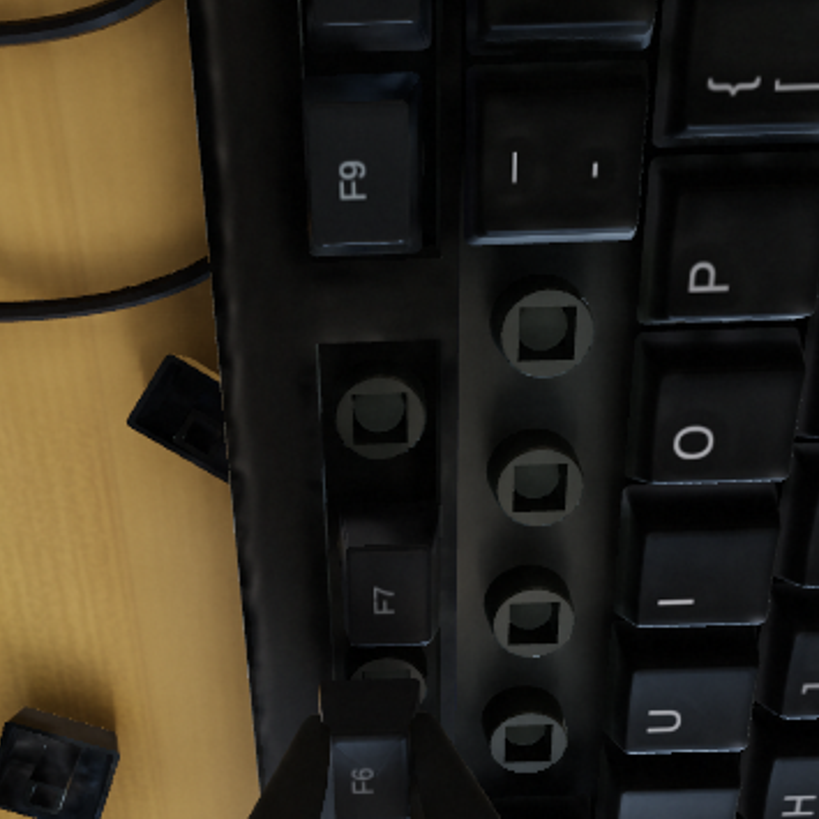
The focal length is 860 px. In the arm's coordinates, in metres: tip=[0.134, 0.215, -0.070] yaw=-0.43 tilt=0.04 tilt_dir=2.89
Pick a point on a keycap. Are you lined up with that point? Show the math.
Keycap: at (35, 746)
Where the gripper would land: (372, 681)
Gap right in the image: about -0.055 m
Gap up in the image: about -0.024 m
Image right, in the arm's axes = (cos(yaw), sin(yaw)) = (cos(-0.43), sin(-0.43)) = (0.909, -0.417)
Image up, in the arm's axes = (-sin(yaw), cos(yaw)) = (0.417, 0.909)
Move = gap right * image right + gap up * image up = -0.055 * (0.909, -0.417) + (-0.024) * (0.417, 0.909) = (-0.060, 0.001) m
New position = tip + move = (0.134, 0.215) + (-0.060, 0.001) = (0.074, 0.216) m
Distance to move = sqrt((-0.060)^2 + 0.001^2) = 0.060 m
Lined up (within 0.02 m)? 0.060 >= 0.02, so no
